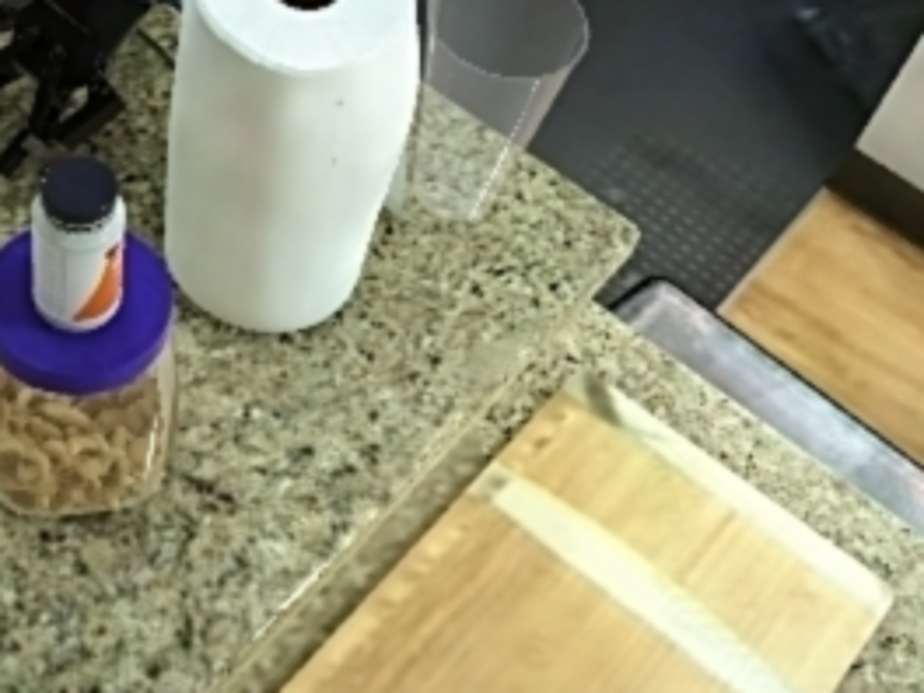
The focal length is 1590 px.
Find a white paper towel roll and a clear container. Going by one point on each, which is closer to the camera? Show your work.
White paper towel roll: pixel (267, 82), depth: about 92.7 cm
Clear container: pixel (516, 50), depth: about 117.3 cm
Comparison: 92.7 < 117.3
Closer: white paper towel roll
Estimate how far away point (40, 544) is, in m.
1.03
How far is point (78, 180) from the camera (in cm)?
85.2
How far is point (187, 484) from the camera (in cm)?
106.9
